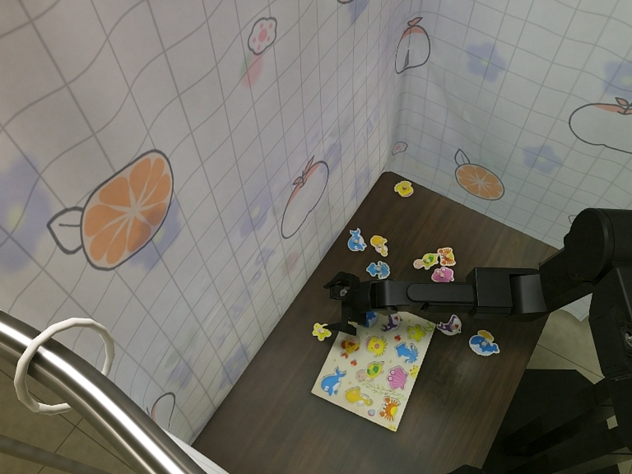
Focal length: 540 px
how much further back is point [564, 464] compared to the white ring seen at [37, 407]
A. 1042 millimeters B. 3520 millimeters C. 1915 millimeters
A
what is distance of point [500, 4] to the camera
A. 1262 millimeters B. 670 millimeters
A
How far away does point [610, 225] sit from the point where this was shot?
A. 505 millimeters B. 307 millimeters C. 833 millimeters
C
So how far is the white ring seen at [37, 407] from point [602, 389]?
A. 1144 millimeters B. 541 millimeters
A
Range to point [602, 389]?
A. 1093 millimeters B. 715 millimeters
A
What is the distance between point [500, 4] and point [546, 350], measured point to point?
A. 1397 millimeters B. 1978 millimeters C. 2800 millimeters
A
